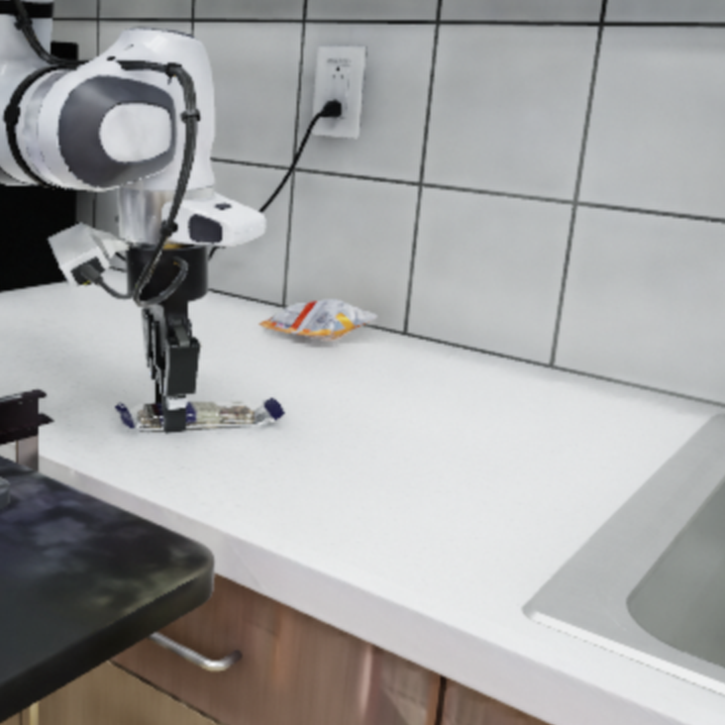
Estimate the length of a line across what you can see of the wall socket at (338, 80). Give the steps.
Real size ≈ 12.1 cm
Edges: (334, 137), (342, 44)
Apparent size = √((342 - 334)² + (137 - 44)²) = 93 px
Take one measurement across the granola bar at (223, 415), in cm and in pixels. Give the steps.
Real size ≈ 9.8 cm
Edges: (186, 417), (284, 412)
Apparent size = √((284 - 186)² + (417 - 412)²) = 98 px
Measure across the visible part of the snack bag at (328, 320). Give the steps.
Real size ≈ 14.0 cm
Edges: (266, 320), (371, 320)
Apparent size = 371 - 266 = 105 px
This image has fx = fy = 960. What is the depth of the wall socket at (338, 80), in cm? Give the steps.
Distance = focal length × real size / apparent size = 960 × 12.1 / 93 = 124.9 cm
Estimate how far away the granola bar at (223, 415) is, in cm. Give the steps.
Distance = focal length × real size / apparent size = 960 × 9.8 / 98 = 96.0 cm
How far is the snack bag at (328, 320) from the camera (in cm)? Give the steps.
Distance = focal length × real size / apparent size = 960 × 14.0 / 105 = 128.0 cm
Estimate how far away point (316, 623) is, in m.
0.710
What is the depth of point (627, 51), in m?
1.065
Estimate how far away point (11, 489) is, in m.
0.682
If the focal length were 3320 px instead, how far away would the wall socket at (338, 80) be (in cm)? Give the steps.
Distance = focal length × real size / apparent size = 3320 × 12.1 / 93 = 432.0 cm
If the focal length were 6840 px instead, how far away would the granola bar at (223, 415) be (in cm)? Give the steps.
Distance = focal length × real size / apparent size = 6840 × 9.8 / 98 = 684.0 cm
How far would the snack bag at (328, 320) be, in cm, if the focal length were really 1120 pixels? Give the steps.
Distance = focal length × real size / apparent size = 1120 × 14.0 / 105 = 149.3 cm
